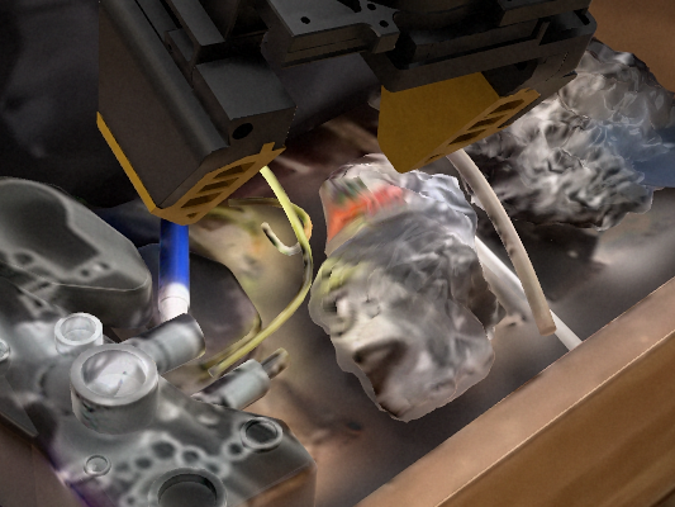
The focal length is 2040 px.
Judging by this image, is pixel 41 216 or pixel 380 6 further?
pixel 41 216

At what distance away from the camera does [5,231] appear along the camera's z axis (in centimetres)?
70.9

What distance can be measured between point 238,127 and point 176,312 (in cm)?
22.1

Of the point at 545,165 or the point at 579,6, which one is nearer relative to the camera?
the point at 579,6

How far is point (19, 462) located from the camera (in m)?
0.670

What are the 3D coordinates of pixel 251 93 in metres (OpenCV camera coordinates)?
(-0.022, -0.040, 0.513)

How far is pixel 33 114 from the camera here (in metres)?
0.759

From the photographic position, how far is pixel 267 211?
2.642ft

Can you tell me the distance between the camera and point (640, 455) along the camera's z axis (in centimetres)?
71.4

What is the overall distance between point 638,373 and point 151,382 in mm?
161

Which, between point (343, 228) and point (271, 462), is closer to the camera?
point (271, 462)

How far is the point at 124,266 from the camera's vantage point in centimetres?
69.9

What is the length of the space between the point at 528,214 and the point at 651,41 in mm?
104

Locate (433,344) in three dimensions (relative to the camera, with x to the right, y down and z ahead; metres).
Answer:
(0.033, 0.031, 0.703)

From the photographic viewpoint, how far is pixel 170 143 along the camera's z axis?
0.524m

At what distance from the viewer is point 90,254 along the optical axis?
702 millimetres

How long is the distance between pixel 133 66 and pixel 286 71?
0.851 ft
